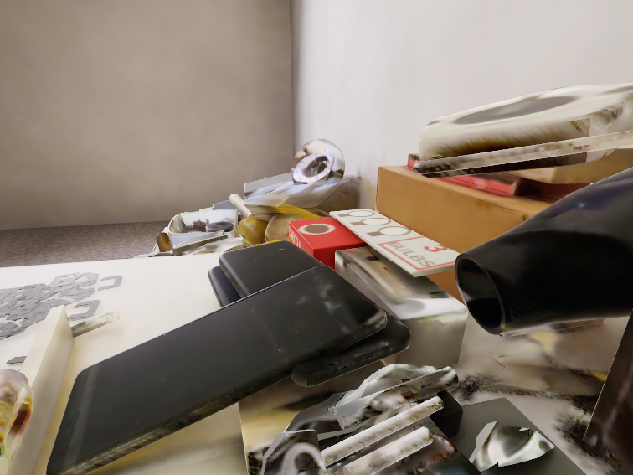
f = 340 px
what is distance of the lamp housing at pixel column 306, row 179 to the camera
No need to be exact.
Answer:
104cm
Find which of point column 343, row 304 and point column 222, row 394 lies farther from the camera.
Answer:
point column 343, row 304
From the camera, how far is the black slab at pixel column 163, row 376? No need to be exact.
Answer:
18cm
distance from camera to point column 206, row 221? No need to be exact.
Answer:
89cm
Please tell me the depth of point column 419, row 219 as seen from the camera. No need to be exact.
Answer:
33cm
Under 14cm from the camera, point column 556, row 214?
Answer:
no
